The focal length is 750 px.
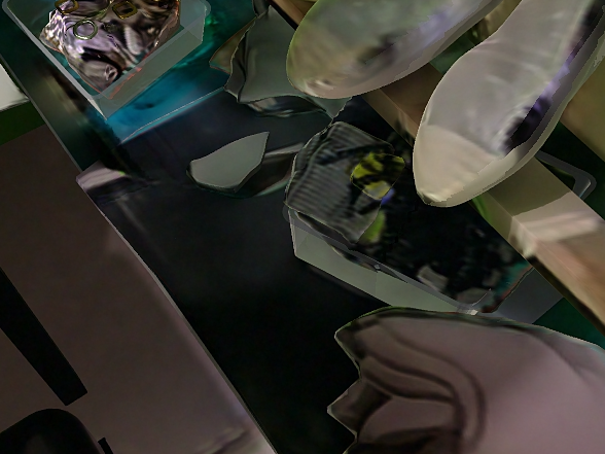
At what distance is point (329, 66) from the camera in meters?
0.41

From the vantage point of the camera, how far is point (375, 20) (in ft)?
1.37

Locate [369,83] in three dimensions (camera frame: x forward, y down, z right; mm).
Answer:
(426, -81, 38)

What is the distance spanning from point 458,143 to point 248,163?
34.0 cm

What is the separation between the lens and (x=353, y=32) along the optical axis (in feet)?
1.36

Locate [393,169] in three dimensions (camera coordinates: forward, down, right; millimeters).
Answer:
(613, -47, 75)

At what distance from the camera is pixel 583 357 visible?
54.9 centimetres

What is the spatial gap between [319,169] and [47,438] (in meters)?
0.57

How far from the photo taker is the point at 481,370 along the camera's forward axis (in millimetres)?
546

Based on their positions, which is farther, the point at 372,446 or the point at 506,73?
the point at 372,446

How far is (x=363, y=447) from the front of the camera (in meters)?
0.54

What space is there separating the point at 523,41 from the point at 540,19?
0.02 metres

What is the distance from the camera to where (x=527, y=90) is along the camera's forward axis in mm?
385

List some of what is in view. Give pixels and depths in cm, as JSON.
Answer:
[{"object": "off-white shoe", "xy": [506, 95], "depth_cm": 38.3}]

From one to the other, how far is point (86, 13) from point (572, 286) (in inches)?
22.40

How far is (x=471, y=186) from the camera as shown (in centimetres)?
37.5

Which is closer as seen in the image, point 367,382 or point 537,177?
point 537,177

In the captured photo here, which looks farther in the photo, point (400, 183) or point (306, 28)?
point (400, 183)
